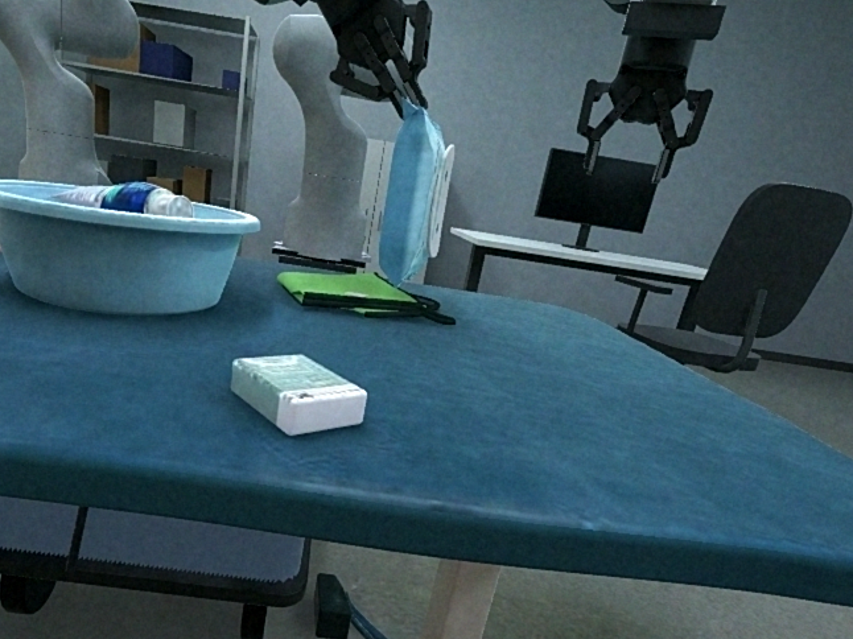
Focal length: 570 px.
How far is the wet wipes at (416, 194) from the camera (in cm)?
57.3
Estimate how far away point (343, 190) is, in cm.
100.3
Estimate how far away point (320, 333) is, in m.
0.542
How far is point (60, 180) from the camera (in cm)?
101.7
